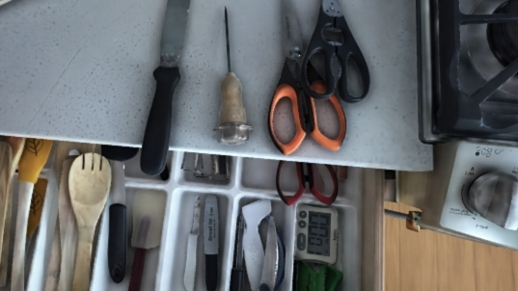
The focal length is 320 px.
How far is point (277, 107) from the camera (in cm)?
39.0
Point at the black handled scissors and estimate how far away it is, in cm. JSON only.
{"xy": [330, 9], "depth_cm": 40.1}
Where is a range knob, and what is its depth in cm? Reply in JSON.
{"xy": [496, 198], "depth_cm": 33.4}
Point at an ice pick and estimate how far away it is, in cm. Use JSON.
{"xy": [231, 91], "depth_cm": 36.8}
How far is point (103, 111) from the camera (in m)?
0.393
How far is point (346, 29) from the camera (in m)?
0.395
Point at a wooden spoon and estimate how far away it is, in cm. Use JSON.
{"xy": [86, 188], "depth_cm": 47.1}
